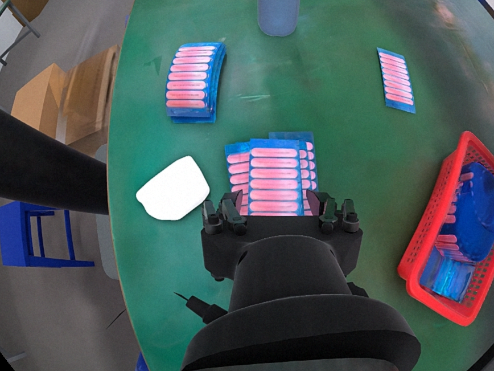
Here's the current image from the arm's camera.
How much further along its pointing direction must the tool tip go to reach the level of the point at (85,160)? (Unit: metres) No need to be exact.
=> around 0.13 metres
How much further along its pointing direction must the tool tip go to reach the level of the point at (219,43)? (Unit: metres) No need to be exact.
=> around 0.07 metres
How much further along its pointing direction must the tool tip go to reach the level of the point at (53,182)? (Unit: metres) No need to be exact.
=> around 0.02 metres
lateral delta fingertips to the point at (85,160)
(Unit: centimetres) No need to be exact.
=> left 37 centimetres
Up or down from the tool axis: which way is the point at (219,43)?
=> up
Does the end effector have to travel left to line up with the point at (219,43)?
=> yes
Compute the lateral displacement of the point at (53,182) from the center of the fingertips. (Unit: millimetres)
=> left 365 millimetres
